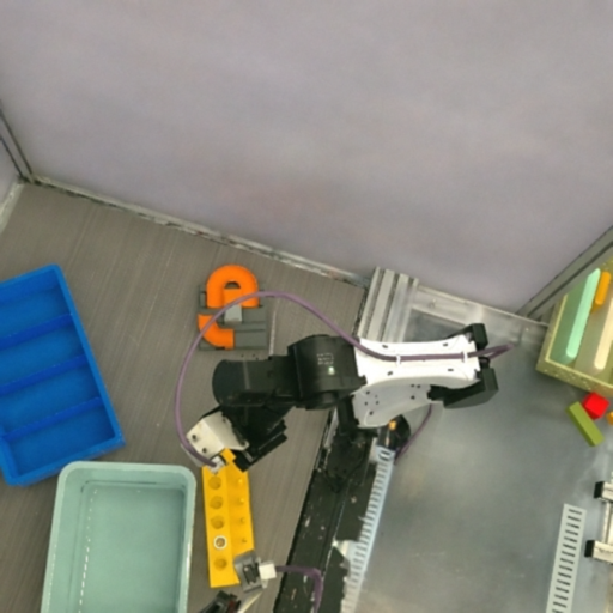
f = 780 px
1. Give me the depth of the gray ridged block seen at <240, 317>. Tell me briefly.
1.45 meters from the camera.
2. Is point <472, 274> more than 0.6 meters from where the picture was taken? True or false?
True
3. Guess how far point <612, 229> is from the lens. Tell me briefly.
Approximately 1.16 meters.
4. Checking: how far is point <337, 466> from my camera right now? Tell me briefly.
About 1.38 meters from the camera.
5. Is point <377, 95> less than 2 meters from the camera? True or false?
True
